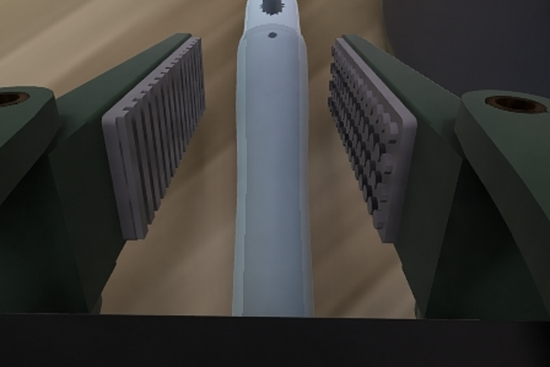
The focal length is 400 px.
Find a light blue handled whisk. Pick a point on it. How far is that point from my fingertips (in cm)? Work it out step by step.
Where the fingertips would meet: pixel (266, 74), depth ≈ 11.9 cm
Light blue handled whisk: pixel (271, 203), depth ≈ 11.1 cm
Ahead = object depth - fingertip depth = 11.1 - 11.9 = -0.8 cm
Right of the fingertips ≈ 0.2 cm
Down from the fingertips ≈ 3.7 cm
Total distance = √(ahead² + right² + down²) = √((-0.8)² + 0.2² + 3.7²) = 3.8 cm
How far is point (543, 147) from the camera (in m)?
0.033
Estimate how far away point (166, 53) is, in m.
0.090
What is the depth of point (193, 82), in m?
0.105
